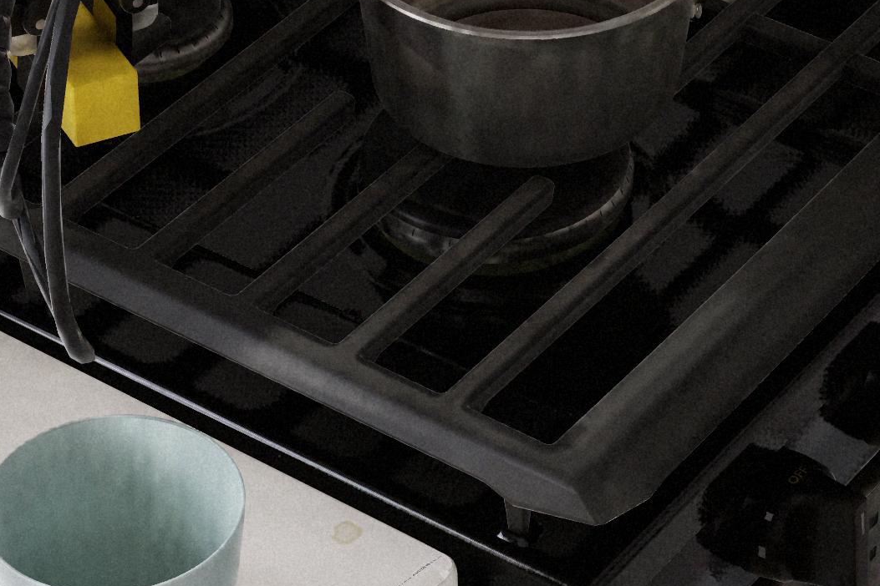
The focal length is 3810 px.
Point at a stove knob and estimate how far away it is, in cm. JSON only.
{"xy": [821, 551], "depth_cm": 152.0}
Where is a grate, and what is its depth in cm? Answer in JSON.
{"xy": [600, 449], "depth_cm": 141.5}
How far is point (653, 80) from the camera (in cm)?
154.4
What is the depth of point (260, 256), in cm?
161.8
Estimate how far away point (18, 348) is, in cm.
152.9
